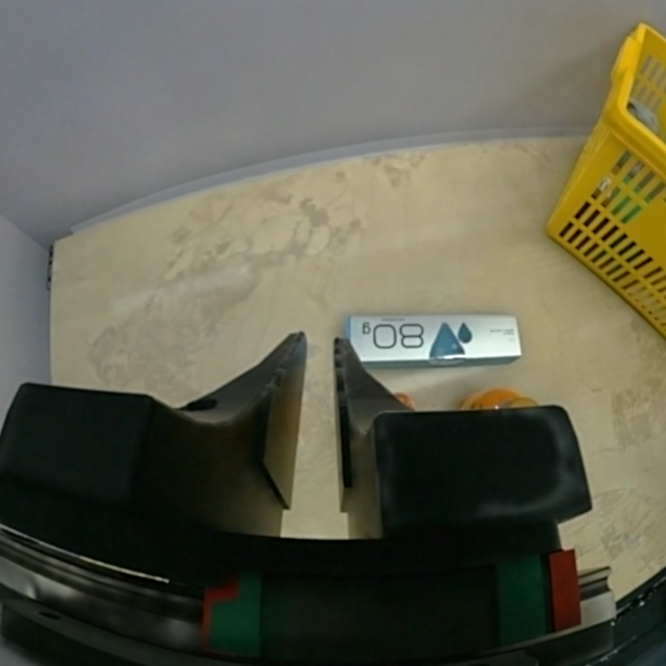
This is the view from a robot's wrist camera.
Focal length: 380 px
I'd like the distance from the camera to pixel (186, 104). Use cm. 34.5 centimetres
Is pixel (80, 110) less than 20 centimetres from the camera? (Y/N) N
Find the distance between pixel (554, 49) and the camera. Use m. 0.350 metres
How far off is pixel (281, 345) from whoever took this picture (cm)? 12.5 centimetres
